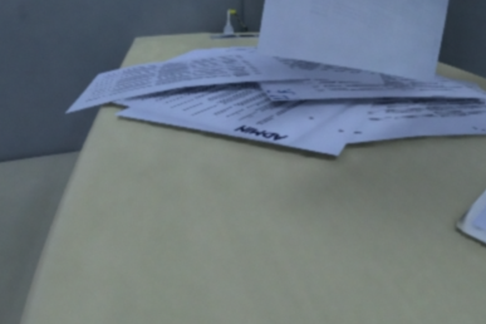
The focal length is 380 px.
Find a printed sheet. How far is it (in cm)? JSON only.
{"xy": [220, 69], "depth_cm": 45.9}
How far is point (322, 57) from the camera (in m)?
0.230
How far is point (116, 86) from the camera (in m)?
0.446
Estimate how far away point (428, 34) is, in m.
0.329
